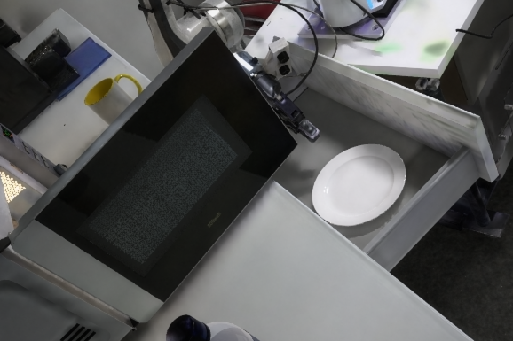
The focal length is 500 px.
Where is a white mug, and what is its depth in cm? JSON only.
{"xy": [114, 103], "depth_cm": 108.1}
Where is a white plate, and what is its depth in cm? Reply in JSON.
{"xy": [364, 187], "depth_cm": 94.9}
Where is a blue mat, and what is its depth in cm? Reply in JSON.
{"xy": [83, 65], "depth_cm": 149.4}
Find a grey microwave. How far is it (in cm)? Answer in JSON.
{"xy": [143, 200], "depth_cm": 65.7}
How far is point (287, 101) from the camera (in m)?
0.951
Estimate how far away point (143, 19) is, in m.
2.217
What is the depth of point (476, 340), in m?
1.374
